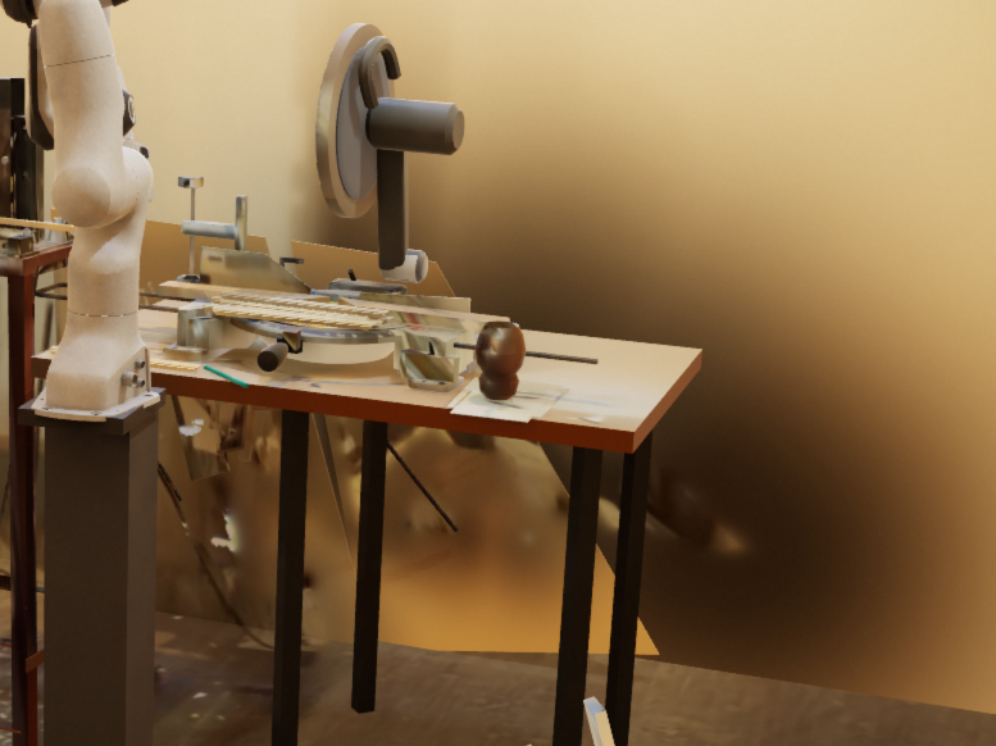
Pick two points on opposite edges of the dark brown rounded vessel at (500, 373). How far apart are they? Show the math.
Actual size ≈ 10.8 cm
Edge pixels: (500, 335), (500, 399)
Size in pixels = 399 - 335 = 64 px
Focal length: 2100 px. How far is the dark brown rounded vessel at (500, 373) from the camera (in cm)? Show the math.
Depth = focal length * actual size / size in pixels = 2100 * 10.8 / 64 = 354.4 cm
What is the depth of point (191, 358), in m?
3.632
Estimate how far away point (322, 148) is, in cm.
354.1
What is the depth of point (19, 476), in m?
3.805
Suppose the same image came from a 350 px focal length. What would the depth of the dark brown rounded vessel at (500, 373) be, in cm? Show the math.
Depth = focal length * actual size / size in pixels = 350 * 10.8 / 64 = 59.1 cm
